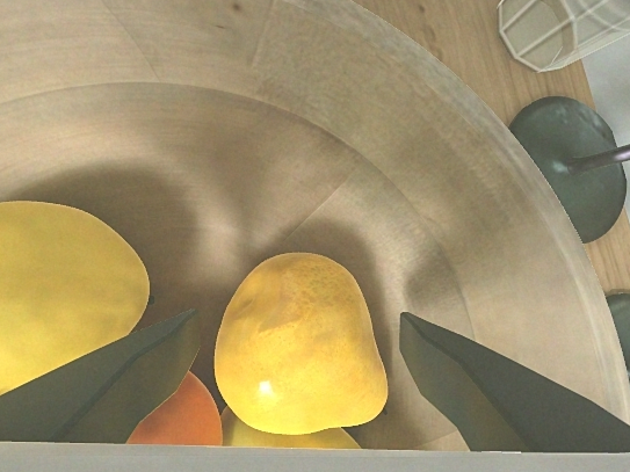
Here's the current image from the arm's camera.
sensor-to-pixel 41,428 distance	6 cm
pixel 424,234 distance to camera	16 cm
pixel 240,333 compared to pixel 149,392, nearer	pixel 149,392
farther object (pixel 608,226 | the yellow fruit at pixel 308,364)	pixel 608,226
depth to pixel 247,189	17 cm
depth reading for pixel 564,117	29 cm
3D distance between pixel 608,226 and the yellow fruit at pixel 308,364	29 cm
